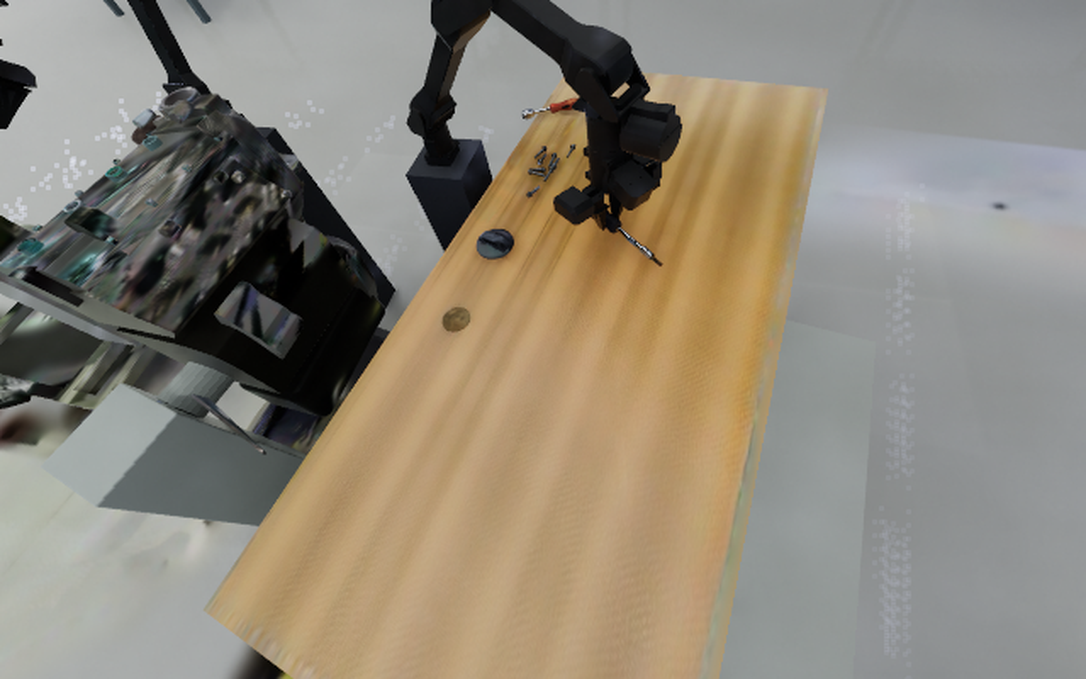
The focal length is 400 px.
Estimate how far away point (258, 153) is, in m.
0.769
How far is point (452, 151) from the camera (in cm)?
90.6
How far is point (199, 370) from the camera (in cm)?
83.1
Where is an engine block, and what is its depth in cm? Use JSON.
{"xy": [201, 270], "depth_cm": 68.1}
